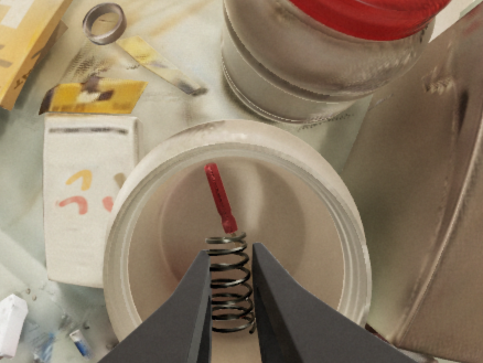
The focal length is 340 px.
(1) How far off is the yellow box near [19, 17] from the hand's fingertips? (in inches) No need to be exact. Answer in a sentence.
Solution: The Euclidean distance from the gripper fingertips to the yellow box near [19, 17] is 14 in.
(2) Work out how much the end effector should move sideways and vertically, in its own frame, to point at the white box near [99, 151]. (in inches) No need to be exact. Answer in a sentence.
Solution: Aligning the claw with the white box near [99, 151] in the end effector's frame takes 5 in left and 2 in down.
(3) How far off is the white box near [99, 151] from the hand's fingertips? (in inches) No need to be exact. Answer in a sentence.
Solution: The Euclidean distance from the gripper fingertips to the white box near [99, 151] is 9 in.
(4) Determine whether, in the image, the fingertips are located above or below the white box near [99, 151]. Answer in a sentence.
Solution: The fingertips appear below the white box near [99, 151] in the image.
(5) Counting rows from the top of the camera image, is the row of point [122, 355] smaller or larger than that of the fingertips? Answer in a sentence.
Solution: The row number is larger for point [122, 355].
